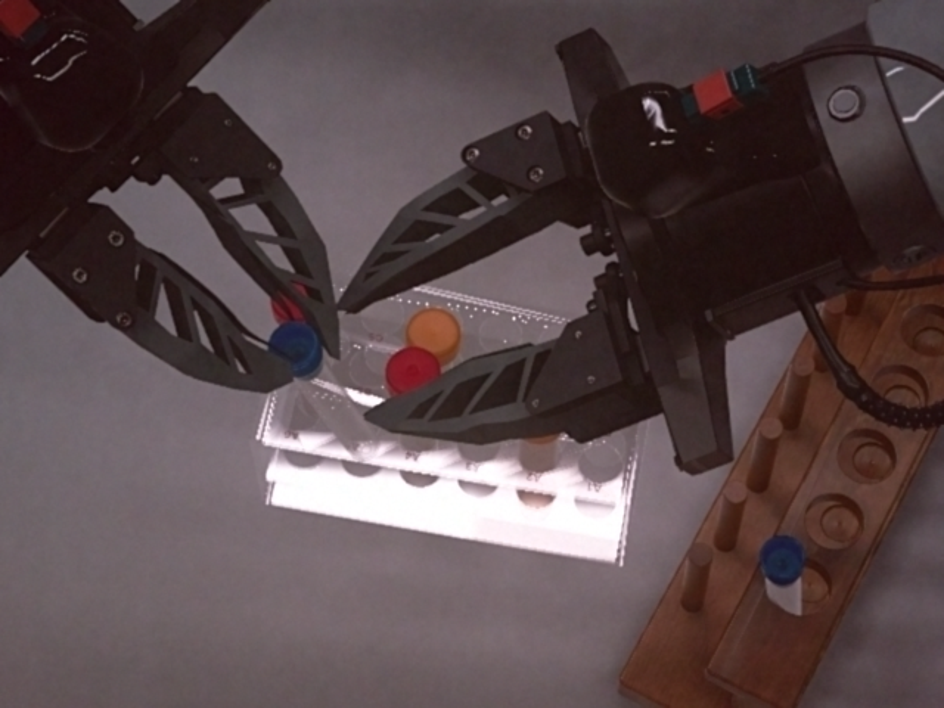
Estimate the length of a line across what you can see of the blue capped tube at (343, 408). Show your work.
True span ≈ 1.3 cm
Edges: (325, 421), (355, 401)
Span in the image = √((355 − 325)² + (421 − 401)²) = 36 px
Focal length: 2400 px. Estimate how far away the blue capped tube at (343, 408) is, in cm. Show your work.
Depth = focal length × true span / span in the image = 2400 × 1.3 / 36 = 86.7 cm
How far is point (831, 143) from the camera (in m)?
0.696
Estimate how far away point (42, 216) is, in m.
0.714
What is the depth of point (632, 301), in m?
0.736
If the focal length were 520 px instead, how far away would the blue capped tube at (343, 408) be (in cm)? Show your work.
Depth = focal length × true span / span in the image = 520 × 1.3 / 36 = 18.8 cm
